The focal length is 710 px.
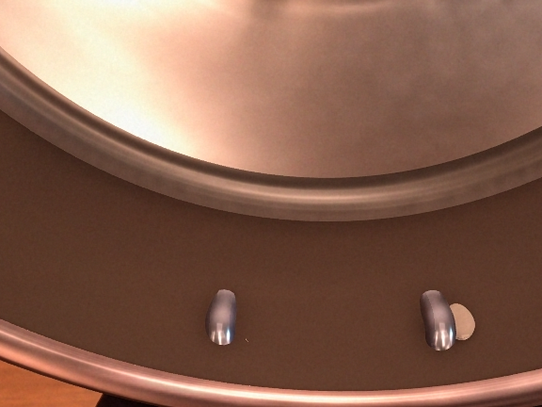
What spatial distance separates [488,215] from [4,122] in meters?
0.050

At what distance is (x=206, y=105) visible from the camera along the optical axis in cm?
7.3

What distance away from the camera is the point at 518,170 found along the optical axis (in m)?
0.075

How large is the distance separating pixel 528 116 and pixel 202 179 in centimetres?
3.5

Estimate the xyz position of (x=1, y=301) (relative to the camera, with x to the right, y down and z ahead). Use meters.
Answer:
(-0.021, 0.008, 0.057)

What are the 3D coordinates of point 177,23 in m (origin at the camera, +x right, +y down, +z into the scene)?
(-0.009, -0.017, 0.068)

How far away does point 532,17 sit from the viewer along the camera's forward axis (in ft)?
0.218

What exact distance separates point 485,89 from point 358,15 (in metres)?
0.015

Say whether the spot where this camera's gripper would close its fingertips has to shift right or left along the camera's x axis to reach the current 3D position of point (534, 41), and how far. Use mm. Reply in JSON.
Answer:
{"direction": "right", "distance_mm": 19}

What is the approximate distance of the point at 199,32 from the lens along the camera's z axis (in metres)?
0.069

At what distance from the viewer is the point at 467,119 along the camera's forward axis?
0.073m

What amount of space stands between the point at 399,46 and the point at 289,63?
0.036 ft

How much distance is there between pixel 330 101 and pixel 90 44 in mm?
24

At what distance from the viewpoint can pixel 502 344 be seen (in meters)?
0.061

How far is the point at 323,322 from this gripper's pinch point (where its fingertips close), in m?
0.022

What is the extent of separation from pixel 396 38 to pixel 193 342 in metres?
0.035

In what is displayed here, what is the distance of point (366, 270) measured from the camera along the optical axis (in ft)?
0.235

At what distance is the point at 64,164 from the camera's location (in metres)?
0.072

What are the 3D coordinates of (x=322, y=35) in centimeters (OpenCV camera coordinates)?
(0.5, -1.6, 6.8)

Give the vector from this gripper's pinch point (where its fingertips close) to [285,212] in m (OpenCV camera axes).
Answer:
(-0.005, -0.021, -0.007)

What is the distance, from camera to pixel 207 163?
0.078 meters
